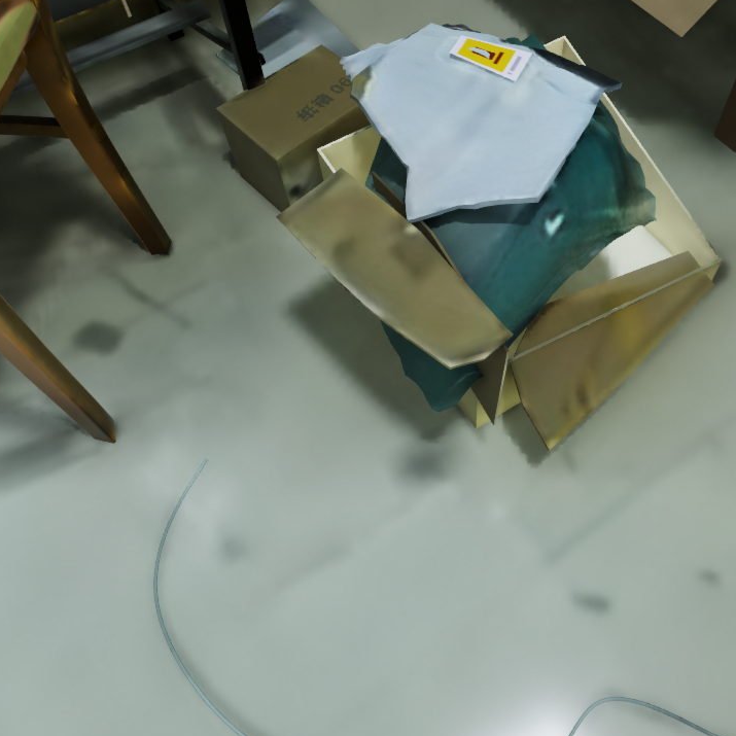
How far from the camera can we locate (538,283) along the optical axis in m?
0.82

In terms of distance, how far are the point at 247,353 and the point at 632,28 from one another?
3.083 ft

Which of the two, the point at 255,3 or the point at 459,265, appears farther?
the point at 255,3

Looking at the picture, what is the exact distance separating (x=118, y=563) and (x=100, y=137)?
0.52 meters

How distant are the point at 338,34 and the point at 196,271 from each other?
21.98 inches

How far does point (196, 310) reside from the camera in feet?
3.69

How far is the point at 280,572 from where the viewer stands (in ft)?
3.11

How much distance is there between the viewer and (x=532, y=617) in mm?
892

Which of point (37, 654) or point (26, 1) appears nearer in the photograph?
point (26, 1)

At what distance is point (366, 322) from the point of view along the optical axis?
1087 millimetres

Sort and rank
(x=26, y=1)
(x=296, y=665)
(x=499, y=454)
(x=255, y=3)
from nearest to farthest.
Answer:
(x=26, y=1) < (x=296, y=665) < (x=499, y=454) < (x=255, y=3)

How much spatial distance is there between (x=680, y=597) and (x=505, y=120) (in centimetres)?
57.7

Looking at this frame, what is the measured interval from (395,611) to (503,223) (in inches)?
18.07

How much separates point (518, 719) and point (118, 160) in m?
0.83

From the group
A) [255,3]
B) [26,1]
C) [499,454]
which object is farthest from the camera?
[255,3]

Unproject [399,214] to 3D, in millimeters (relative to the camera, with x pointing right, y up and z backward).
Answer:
(35, 165, -792)

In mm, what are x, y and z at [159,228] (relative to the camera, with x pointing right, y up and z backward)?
(-308, 211, -1134)

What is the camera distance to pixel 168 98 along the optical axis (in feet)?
4.39

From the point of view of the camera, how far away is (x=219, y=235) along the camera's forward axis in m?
1.19

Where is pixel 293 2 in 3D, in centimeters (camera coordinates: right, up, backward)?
(-14.8, 71.9, -141.7)

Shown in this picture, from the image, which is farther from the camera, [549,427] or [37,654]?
[37,654]

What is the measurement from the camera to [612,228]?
32.88 inches

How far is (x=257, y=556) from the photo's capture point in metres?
0.96
